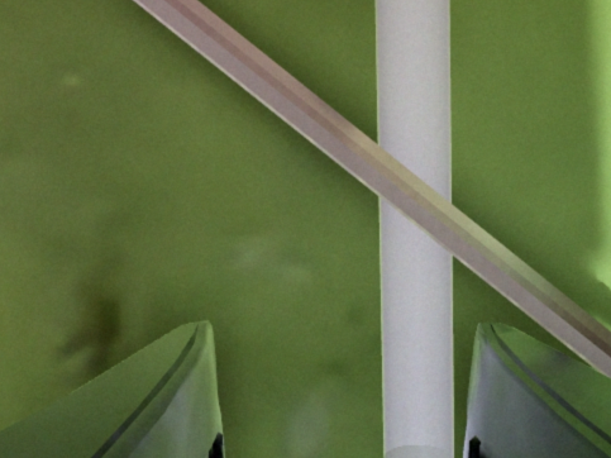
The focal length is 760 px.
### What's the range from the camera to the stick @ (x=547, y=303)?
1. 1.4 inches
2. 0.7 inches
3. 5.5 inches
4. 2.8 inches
4.

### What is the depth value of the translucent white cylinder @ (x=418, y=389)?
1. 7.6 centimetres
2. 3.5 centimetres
1.

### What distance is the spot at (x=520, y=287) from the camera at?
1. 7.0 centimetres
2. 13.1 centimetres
1.

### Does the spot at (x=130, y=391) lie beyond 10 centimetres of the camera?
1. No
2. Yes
1.

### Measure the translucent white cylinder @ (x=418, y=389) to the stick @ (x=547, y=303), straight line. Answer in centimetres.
1.5 centimetres

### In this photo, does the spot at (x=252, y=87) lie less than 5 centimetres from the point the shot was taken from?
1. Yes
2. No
2.

